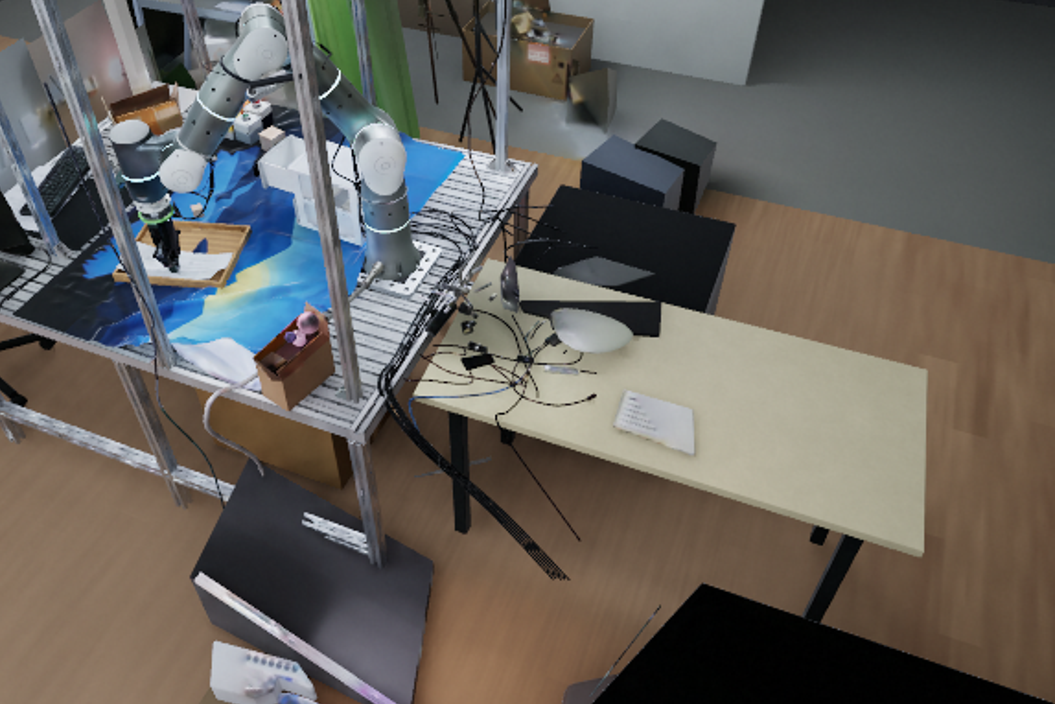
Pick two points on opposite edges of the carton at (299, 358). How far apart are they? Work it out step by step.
Real span ≈ 23.4 cm
Opposite edges: (263, 396), (329, 327)
Span in pixels = sqrt((329 - 263)^2 + (396 - 327)^2) = 95 px
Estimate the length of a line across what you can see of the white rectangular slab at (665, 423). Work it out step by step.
Real span ≈ 18.7 cm
Opposite edges: (618, 407), (693, 433)
Span in pixels = sqrt((693 - 618)^2 + (433 - 407)^2) = 79 px
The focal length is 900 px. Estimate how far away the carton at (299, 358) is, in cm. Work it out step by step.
Depth = focal length * real span / span in pixels = 900 * 23.4 / 95 = 221.7 cm
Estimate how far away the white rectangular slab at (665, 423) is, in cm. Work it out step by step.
Depth = focal length * real span / span in pixels = 900 * 18.7 / 79 = 213.0 cm
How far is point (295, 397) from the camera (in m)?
2.171
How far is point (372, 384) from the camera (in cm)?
223.4
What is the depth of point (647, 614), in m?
2.591
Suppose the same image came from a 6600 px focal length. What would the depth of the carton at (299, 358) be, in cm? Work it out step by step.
Depth = focal length * real span / span in pixels = 6600 * 23.4 / 95 = 1625.7 cm
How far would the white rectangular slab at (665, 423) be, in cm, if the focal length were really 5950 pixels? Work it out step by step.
Depth = focal length * real span / span in pixels = 5950 * 18.7 / 79 = 1408.4 cm
